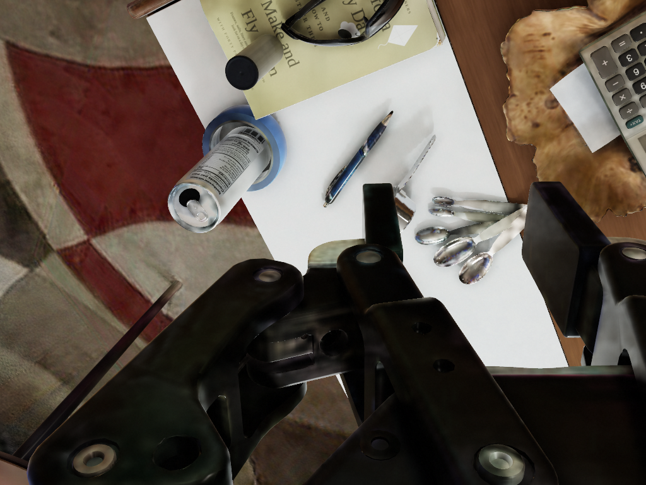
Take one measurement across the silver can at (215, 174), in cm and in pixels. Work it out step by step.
True size ≈ 5.5 cm
Opposite edges: (200, 159), (239, 198)
Apparent size = √((239 − 200)² + (198 − 159)²) = 55 px
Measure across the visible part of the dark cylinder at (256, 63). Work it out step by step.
True size ≈ 3.0 cm
Opposite edges: (242, 49), (266, 73)
Apparent size = √((266 − 242)² + (73 − 49)²) = 34 px
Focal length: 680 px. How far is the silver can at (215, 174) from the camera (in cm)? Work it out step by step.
Depth = focal length × true size / apparent size = 680 × 5.5 / 55 = 68.0 cm
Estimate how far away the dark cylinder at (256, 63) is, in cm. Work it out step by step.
Depth = focal length × true size / apparent size = 680 × 3.0 / 34 = 60.0 cm
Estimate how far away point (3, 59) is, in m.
1.279
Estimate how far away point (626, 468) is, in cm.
8.2
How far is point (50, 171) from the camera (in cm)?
138.2
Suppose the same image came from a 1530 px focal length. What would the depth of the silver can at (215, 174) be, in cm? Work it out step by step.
Depth = focal length × true size / apparent size = 1530 × 5.5 / 55 = 153.0 cm
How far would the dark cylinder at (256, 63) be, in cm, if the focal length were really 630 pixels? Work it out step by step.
Depth = focal length × true size / apparent size = 630 × 3.0 / 34 = 55.6 cm
